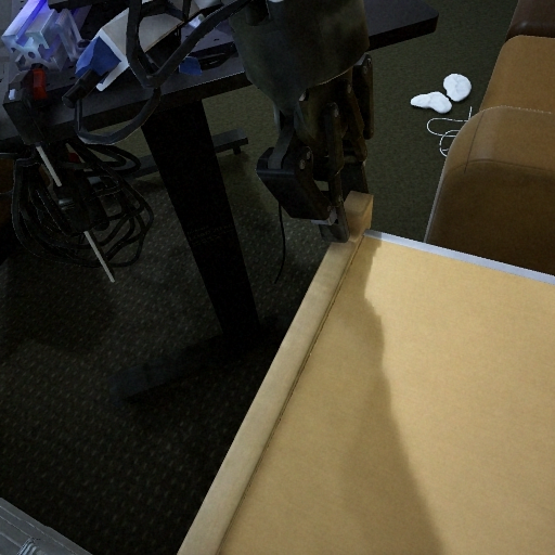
How far off is the spot at pixel column 47, row 302 from the spot at pixel column 39, row 400 in centimetres? Answer in a sentence. The straight-line distance between the spot at pixel column 39, row 400 and the spot at pixel column 47, row 302 is 30 centimeters.
How far apart are the spot at pixel column 82, row 487 and the spot at pixel column 160, row 106 in real space, point to point in centimetres? Answer in a sentence. The vector from the spot at pixel column 82, row 487 to the spot at pixel column 160, row 106 has a length of 83 centimeters.
Which one is closer to the lens, the spot at pixel column 82, row 487 or the spot at pixel column 140, row 318, in this image? Answer in a sentence. Weighing the spot at pixel column 82, row 487 against the spot at pixel column 140, row 318 for camera distance, the nearer is the spot at pixel column 82, row 487.
The spot at pixel column 39, row 400 — depth in centimetres? Answer in a sentence. From the viewpoint of this photo, the spot at pixel column 39, row 400 is 104 centimeters away.
